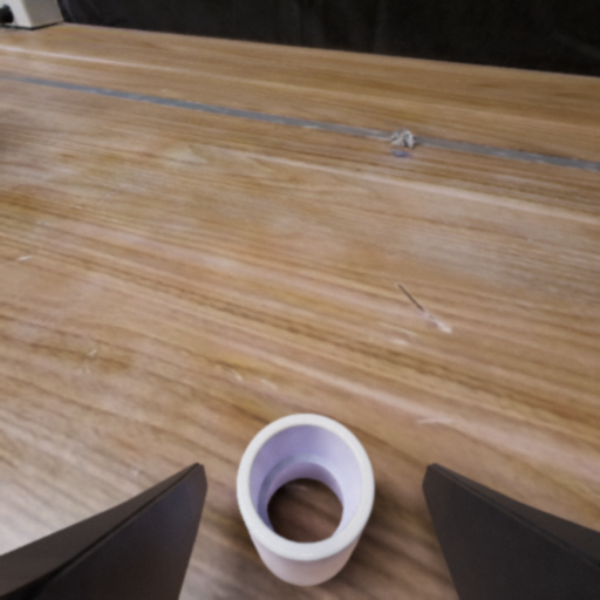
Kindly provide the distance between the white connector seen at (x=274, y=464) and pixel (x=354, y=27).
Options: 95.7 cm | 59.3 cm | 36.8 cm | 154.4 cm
59.3 cm

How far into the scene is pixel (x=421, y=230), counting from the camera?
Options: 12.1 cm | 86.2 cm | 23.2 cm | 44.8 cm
23.2 cm

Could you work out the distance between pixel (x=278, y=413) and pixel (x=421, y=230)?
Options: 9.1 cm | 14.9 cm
14.9 cm

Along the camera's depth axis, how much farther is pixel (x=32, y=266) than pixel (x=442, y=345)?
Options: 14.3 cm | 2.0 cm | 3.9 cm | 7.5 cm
3.9 cm

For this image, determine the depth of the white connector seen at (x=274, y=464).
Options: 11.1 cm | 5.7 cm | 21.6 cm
11.1 cm

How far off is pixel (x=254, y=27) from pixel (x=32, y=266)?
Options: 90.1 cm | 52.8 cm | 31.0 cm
52.8 cm

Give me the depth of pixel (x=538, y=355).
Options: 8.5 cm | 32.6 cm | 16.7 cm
16.7 cm

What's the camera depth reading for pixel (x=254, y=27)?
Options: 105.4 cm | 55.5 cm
55.5 cm

